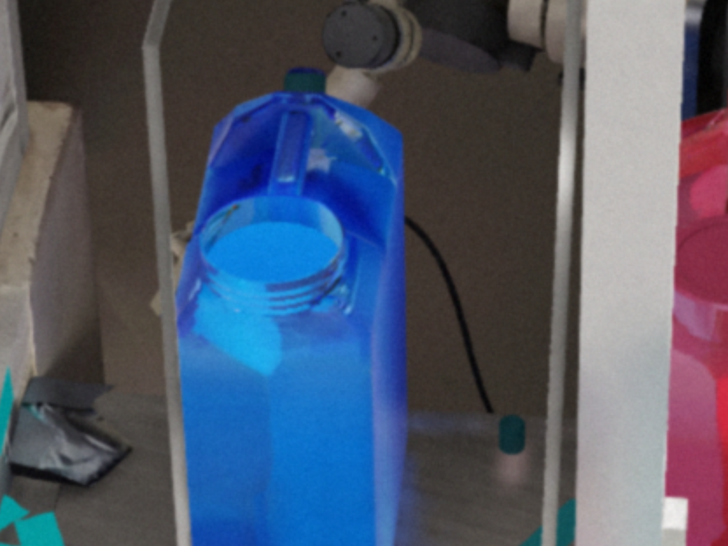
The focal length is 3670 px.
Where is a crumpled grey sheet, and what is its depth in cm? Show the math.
Location: (63, 426)
Endpoints: (15, 424), (127, 440)
Span in pixels = √((127 − 15)² + (440 − 424)²) = 113 px
Real span ≈ 10.4 cm
Distance = focal length × real span ÷ span in pixels = 3670 × 10.4 ÷ 113 = 337.8 cm
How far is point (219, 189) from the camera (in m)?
3.045
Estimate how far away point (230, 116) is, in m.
3.079
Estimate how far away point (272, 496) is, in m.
2.995
